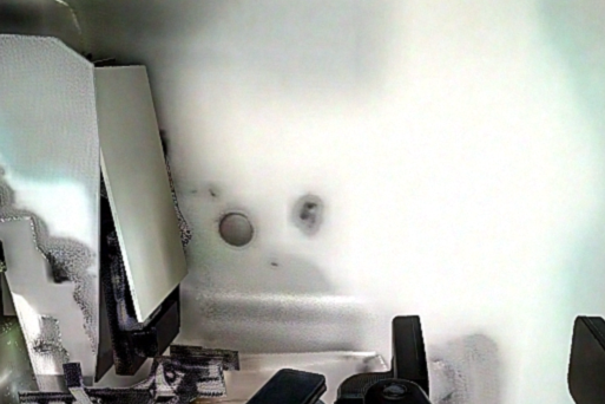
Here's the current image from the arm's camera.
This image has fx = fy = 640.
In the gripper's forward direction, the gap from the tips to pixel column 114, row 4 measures 35.8 cm.
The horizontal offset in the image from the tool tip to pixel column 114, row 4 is 22.7 cm left.
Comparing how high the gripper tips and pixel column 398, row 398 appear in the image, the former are higher.
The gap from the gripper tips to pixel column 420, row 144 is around 35.3 cm.
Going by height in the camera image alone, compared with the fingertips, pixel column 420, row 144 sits higher.
